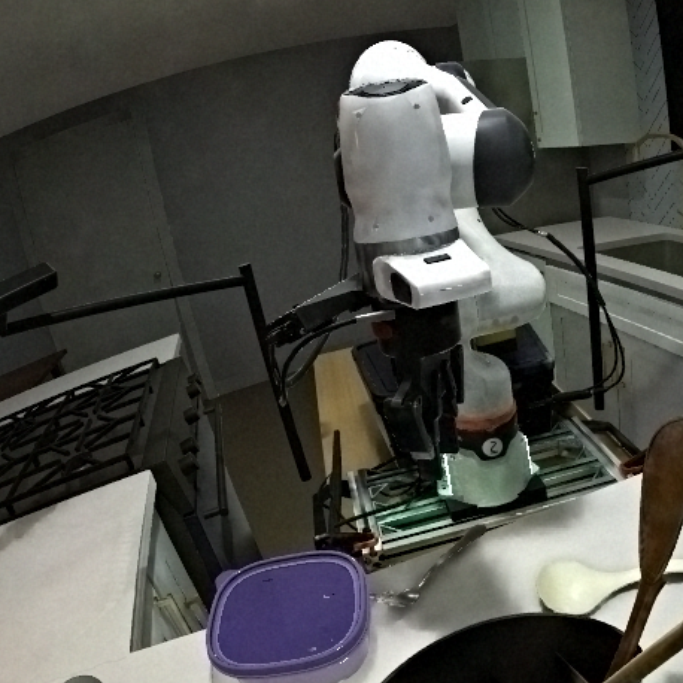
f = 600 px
Quick one: depth of the purple container lid at pixel 270,621? Tell me briefly. Along the camera's viewing axis, the purple container lid at pixel 270,621 is 54.3 centimetres out.
Quick one: depth of the spot at pixel 193,641? Tell me briefly. Along the camera's viewing axis, the spot at pixel 193,641 is 61.1 centimetres out.
Quick one: depth of the spot at pixel 38,582? Tell me briefly. Along the camera's viewing axis, the spot at pixel 38,582 is 81.7 centimetres out.
Quick one: depth of the spot at pixel 41,318? Tell me briefly. Along the camera's viewing axis, the spot at pixel 41,318 is 86.0 centimetres out.
Quick one: depth of the spot at pixel 652,470? Tell me briefly. Along the camera's viewing axis, the spot at pixel 652,470 is 35.8 centimetres out.
Quick one: depth of the spot at pixel 463,513? Tell me briefly. Along the camera's viewing axis, the spot at pixel 463,513 is 94.6 centimetres out.
Is the distance from the camera to the spot at pixel 273,382 greater than the distance to the spot at pixel 400,418? yes
Q: distance between the purple container lid at pixel 270,621 and the spot at pixel 400,418? Tell me briefly. Straight-line distance, the purple container lid at pixel 270,621 to the spot at pixel 400,418: 24.8 centimetres.
